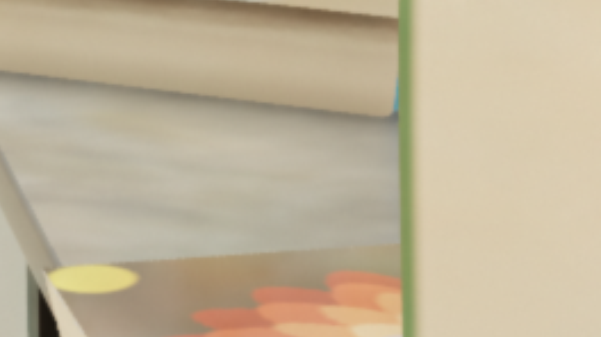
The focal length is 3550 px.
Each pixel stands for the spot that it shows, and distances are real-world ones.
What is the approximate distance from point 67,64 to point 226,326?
363 millimetres

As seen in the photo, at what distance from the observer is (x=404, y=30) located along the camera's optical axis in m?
0.536

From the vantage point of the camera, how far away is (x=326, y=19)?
1004 mm

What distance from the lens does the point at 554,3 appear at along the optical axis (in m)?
0.520

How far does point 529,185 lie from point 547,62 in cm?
2.0

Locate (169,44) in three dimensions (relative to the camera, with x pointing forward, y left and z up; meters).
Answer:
(1.026, 0.038, 0.036)

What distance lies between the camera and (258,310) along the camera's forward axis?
2.286 feet

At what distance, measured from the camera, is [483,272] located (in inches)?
21.23

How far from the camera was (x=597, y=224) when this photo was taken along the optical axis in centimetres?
52.6

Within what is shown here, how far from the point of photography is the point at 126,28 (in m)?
1.030

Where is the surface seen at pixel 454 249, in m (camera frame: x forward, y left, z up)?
(0.541, -0.023, -0.012)

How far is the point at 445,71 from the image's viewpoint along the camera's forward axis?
534 mm

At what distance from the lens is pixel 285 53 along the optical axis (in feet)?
3.318

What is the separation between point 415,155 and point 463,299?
0.023 meters

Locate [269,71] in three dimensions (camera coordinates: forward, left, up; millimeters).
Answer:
(1015, 9, 28)
